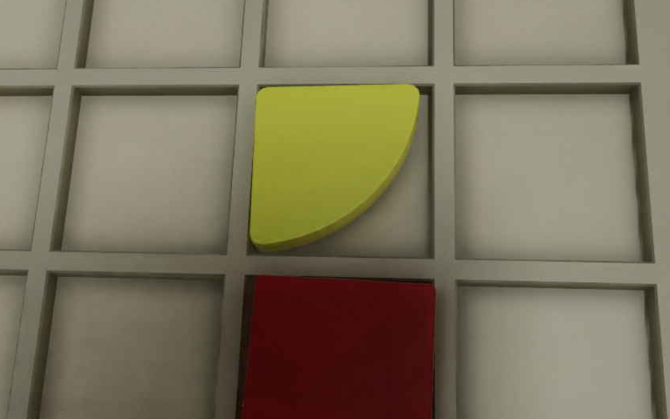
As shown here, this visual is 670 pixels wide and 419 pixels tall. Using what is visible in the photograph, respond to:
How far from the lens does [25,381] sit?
107 millimetres

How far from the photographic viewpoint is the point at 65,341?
0.112m

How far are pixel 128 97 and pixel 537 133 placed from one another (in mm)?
64

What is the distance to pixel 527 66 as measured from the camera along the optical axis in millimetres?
115

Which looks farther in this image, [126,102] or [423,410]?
[126,102]

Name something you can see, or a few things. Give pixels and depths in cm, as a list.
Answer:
- yellow quarter round tile [331, 128]: 11.3 cm
- red square tile [337, 403]: 10.2 cm

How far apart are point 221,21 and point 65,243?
4.3 cm

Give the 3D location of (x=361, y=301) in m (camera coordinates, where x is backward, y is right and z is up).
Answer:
(-0.105, 0.004, -0.013)

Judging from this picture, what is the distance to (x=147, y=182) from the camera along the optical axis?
0.118m

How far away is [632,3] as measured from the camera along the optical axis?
0.117m

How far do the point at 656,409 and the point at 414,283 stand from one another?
3.6 centimetres

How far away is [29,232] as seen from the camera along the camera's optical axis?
11.7 cm

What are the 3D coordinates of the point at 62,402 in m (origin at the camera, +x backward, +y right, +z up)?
(-0.109, -0.039, -0.028)

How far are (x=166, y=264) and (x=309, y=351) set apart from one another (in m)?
0.025

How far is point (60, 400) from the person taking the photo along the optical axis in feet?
0.359

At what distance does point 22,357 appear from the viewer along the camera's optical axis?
0.108 metres
